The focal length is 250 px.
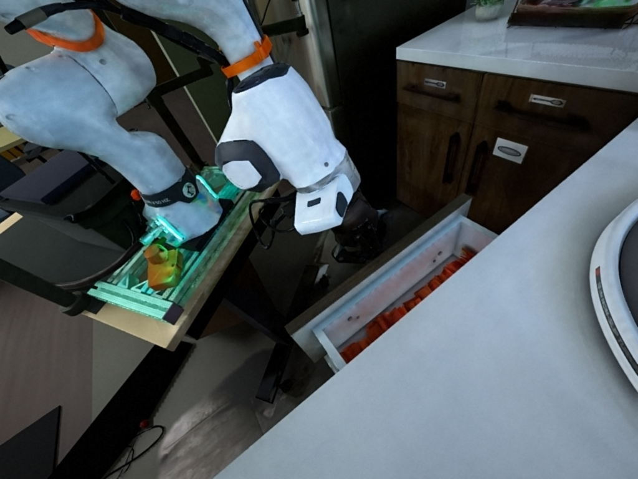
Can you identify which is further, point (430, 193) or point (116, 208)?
point (430, 193)

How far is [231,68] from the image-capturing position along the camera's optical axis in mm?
362

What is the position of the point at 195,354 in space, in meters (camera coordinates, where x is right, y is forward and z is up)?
(-0.624, 1.292, -0.583)

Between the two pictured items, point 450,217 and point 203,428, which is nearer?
point 450,217

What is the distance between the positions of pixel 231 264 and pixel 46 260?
0.665m

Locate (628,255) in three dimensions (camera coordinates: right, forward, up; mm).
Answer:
(345, 284, -18)

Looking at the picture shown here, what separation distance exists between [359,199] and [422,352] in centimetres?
21.3

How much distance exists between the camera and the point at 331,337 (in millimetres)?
437

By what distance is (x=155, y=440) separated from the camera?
3.560 ft

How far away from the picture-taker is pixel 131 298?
1.998 ft

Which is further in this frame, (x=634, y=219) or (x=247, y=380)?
(x=247, y=380)

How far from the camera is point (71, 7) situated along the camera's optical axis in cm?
24.9

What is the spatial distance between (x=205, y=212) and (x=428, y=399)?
0.590 metres

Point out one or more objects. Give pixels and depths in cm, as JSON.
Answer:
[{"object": "snack rack", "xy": [534, 17], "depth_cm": 76.5}, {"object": "drawer", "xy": [568, 121], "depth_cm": 64.6}, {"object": "cabinet door", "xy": [437, 136], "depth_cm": 102.4}]

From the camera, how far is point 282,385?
103.2 cm

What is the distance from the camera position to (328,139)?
310 mm

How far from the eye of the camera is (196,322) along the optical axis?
0.616m

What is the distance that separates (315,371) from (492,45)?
1.327m
